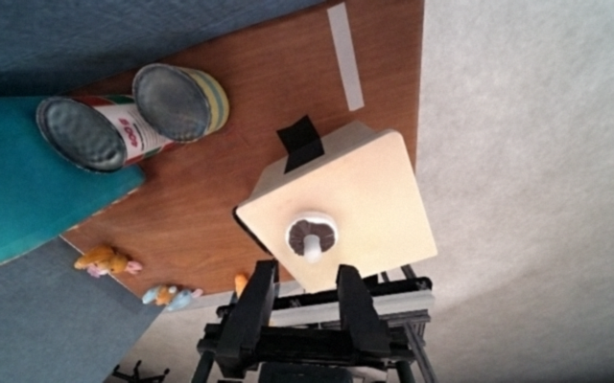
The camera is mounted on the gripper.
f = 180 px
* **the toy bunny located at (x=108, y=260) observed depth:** 311 mm.
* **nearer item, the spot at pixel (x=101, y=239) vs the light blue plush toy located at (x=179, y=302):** The spot at pixel (x=101, y=239).
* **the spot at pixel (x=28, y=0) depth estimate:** 83 mm.
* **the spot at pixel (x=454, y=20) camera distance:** 663 mm.
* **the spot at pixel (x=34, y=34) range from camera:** 105 mm.
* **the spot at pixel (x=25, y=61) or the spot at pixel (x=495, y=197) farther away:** The spot at pixel (x=495, y=197).
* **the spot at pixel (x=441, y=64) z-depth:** 730 mm.
